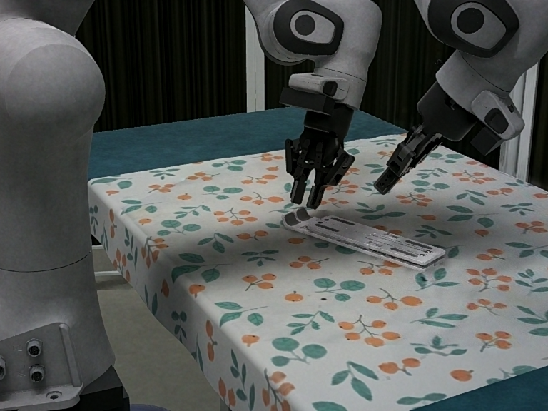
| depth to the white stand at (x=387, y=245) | 1.35 m |
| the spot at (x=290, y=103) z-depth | 1.44 m |
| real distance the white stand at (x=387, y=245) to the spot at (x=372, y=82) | 1.29 m |
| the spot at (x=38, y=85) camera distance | 0.80 m |
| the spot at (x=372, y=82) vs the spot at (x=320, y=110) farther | the spot at (x=372, y=82) |
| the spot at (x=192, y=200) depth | 1.58 m |
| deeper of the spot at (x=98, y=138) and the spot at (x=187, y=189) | the spot at (x=98, y=138) |
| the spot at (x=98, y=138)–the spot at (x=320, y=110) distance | 0.70 m |
